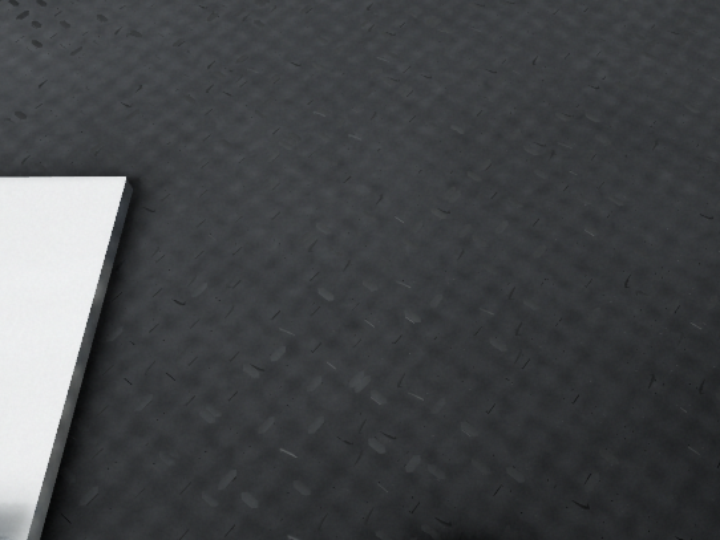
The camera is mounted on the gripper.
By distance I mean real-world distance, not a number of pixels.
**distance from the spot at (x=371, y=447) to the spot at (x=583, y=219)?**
9.8 centimetres or so.

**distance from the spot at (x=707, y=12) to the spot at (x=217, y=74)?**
18.8 centimetres or so.

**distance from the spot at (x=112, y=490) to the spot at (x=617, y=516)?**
13.0 centimetres or so.

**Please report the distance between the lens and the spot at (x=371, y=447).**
Somewhere near 20.0 centimetres.

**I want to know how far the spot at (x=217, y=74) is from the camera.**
27.7 centimetres, roughly.

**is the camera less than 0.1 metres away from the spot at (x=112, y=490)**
No

